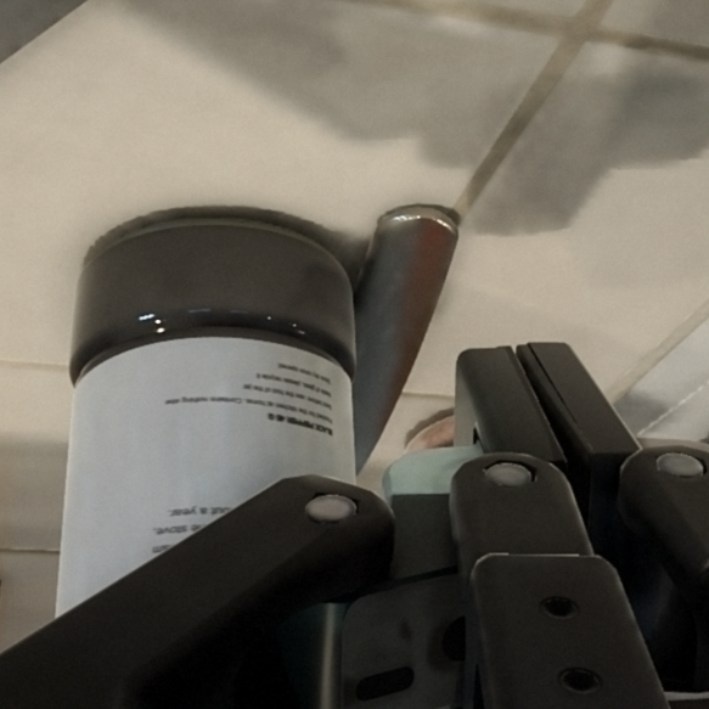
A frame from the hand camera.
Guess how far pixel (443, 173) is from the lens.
That's 0.179 metres.
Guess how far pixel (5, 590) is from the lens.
That's 0.357 metres.
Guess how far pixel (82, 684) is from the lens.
That's 0.092 metres.
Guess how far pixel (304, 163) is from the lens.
That's 0.175 metres.
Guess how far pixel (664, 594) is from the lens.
That's 0.124 metres.
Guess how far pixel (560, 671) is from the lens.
That's 0.087 metres.
